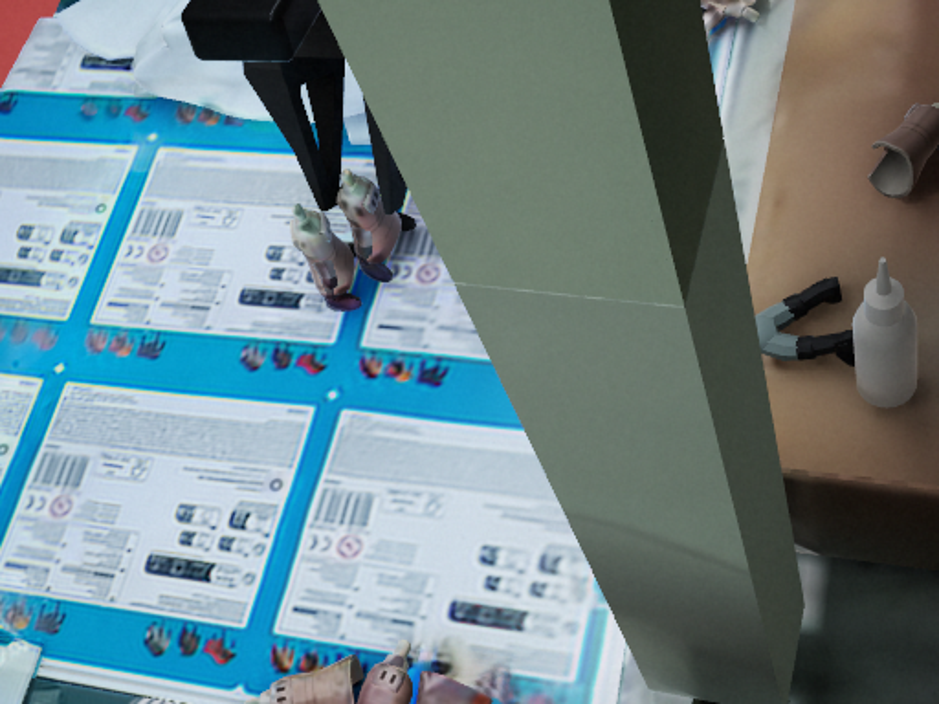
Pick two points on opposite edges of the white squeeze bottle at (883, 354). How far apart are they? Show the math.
Physical span ≈ 2.1 cm
Opposite edges: (854, 354), (916, 354)
Span in the image = 916 - 854 = 62 px
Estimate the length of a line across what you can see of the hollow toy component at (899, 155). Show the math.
Physical span ≈ 4.3 cm
Opposite edges: (877, 190), (934, 102)
Span in the image = sqrt((934 - 877)^2 + (190 - 102)^2) = 105 px
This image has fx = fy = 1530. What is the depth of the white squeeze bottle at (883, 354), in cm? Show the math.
Depth = focal length * physical span / span in the image = 1530 * 2.1 / 62 = 51.8 cm
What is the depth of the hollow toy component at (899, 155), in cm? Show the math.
Depth = focal length * physical span / span in the image = 1530 * 4.3 / 105 = 62.7 cm
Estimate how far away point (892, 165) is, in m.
0.614
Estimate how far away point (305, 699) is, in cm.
61.0
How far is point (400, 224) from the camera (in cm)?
72.1
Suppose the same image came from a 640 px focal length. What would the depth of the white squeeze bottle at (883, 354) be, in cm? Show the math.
Depth = focal length * physical span / span in the image = 640 * 2.1 / 62 = 21.7 cm
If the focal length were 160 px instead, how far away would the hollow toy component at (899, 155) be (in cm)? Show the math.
Depth = focal length * physical span / span in the image = 160 * 4.3 / 105 = 6.6 cm
